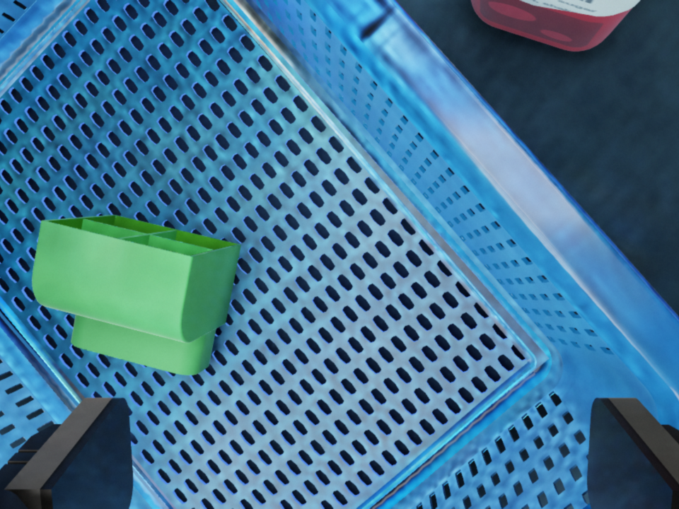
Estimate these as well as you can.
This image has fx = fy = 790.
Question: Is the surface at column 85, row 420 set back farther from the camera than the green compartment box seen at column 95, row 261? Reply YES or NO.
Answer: NO

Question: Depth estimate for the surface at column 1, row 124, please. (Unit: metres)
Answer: 0.374 metres

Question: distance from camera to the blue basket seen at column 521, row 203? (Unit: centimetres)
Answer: 23.9 centimetres

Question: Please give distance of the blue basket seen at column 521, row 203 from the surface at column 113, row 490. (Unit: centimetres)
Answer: 14.9 centimetres

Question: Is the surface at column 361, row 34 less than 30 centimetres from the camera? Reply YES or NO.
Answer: YES

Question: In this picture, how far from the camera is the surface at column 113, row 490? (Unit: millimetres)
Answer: 138 millimetres

